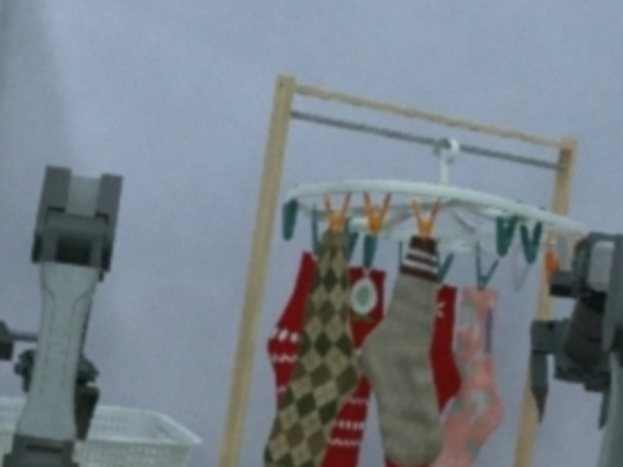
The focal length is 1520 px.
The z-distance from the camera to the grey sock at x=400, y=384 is 189 cm.
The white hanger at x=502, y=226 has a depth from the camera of 193 cm.
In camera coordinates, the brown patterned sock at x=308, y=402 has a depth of 194 cm.
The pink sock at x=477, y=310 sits 228 cm from the camera.
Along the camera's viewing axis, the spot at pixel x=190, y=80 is 240 cm out.
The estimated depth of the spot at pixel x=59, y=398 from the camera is 164 cm.
